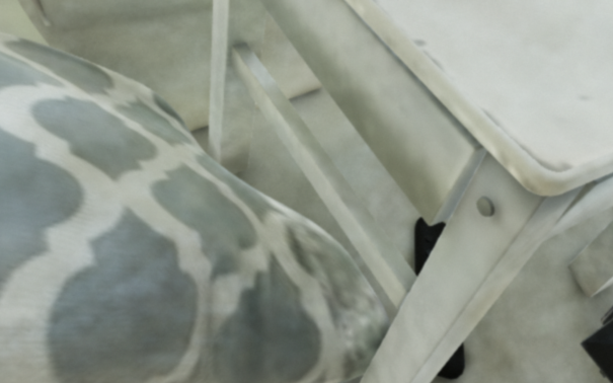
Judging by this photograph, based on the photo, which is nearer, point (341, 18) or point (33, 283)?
point (33, 283)

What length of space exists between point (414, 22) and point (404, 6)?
0.46 inches

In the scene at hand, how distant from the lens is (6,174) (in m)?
0.258

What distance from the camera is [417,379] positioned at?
1.114 feet

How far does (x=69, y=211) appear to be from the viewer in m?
0.258

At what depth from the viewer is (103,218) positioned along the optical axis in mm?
264

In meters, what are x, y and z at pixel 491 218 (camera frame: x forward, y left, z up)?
(0.228, -0.075, -0.011)

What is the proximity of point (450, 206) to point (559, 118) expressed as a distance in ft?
0.195

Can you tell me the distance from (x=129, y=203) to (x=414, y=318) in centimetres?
16.2

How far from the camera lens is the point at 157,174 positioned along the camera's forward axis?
0.338 m

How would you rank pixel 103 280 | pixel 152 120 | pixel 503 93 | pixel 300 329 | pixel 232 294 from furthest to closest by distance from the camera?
pixel 152 120, pixel 300 329, pixel 232 294, pixel 103 280, pixel 503 93

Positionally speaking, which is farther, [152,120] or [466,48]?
[152,120]

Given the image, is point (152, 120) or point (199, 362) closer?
point (199, 362)

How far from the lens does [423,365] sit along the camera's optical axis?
0.316m

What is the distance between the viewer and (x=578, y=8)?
265 millimetres

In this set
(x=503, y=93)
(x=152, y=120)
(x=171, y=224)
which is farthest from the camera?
(x=152, y=120)

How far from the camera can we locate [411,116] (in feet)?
0.802

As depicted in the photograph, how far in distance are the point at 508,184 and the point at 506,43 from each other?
65 millimetres

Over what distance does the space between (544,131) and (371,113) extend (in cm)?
8.7

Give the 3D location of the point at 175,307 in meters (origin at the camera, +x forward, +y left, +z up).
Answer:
(0.272, 0.063, -0.056)

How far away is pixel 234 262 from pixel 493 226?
0.149 meters

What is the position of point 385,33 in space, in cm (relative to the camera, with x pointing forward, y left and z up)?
(24.0, -3.3, 6.7)

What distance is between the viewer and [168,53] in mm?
537
